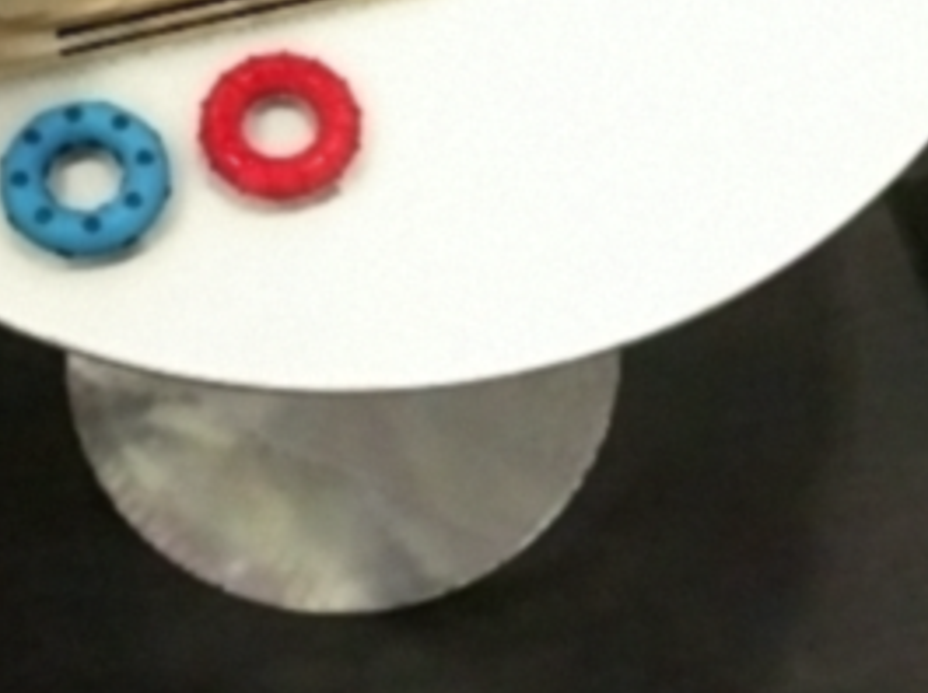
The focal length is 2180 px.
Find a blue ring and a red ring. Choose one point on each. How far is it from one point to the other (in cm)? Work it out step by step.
Blue ring: pixel (120, 134), depth ≈ 124.4 cm
Red ring: pixel (341, 127), depth ≈ 124.8 cm
Gap in the image plane ≈ 12.6 cm
Depth gap = 124.8 - 124.4 = 0.4 cm
Straight-line distance = sqrt(gap in the image plane^2 + depth gap^2) = sqrt(12.6^2 + 0.4^2) = 12.6 cm
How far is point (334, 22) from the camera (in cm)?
130.7
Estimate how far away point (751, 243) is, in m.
1.252
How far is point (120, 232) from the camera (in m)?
1.223
